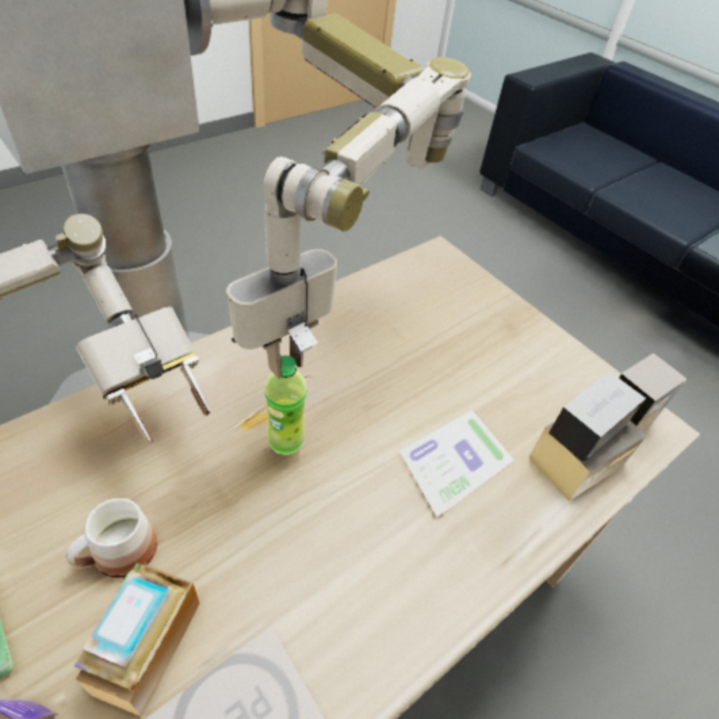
How far from the camera would you say the box at pixel x=580, y=438 is? 0.93 m
Q: distance between the small blue packet at pixel x=129, y=604 and the box at pixel x=580, y=438? 0.69 m
At what distance from the camera does the small blue packet at pixel x=129, y=604 appear? 0.70 m
Which is farther out, the spot at pixel x=148, y=221 or the spot at pixel x=459, y=95? the spot at pixel x=148, y=221
Give me the range from the camera to the white printed sheet at pixel x=451, y=458. 1.04 m
I wonder if the spot at pixel x=142, y=256 is further away from the camera than the spot at pixel x=191, y=30. yes
Quick one: the spot at pixel x=201, y=716 or the spot at pixel x=343, y=58, which is farther out from the camera? the spot at pixel x=343, y=58
I'd like the distance from the camera to the spot at pixel x=4, y=91. 0.73 m
